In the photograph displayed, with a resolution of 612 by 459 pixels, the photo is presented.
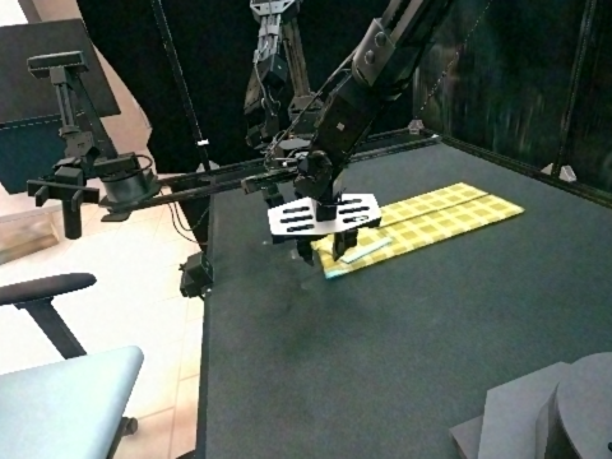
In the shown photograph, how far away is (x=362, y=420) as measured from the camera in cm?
33.0

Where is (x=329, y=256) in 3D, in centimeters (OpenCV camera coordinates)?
(4.4, 4.8, 57.4)

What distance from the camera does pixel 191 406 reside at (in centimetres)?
125.7

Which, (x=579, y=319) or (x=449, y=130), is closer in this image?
(x=579, y=319)

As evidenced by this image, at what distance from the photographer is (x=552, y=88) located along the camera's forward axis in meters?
0.651

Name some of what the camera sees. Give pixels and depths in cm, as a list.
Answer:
- office chair (38, 415): 80.4 cm

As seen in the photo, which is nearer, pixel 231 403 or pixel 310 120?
pixel 231 403

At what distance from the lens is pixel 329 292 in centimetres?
50.7

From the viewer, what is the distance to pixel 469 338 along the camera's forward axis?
387 millimetres

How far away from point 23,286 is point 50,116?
36.21 inches

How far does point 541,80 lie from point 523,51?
84 mm

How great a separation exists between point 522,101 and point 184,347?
1.541m

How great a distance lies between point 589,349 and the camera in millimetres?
343

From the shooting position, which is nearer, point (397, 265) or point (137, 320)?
point (397, 265)

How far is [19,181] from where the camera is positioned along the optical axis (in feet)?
4.512

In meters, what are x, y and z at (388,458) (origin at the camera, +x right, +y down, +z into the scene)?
(0.076, 0.208, 0.295)

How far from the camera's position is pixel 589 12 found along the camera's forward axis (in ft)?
1.750

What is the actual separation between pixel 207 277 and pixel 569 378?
1.612 ft
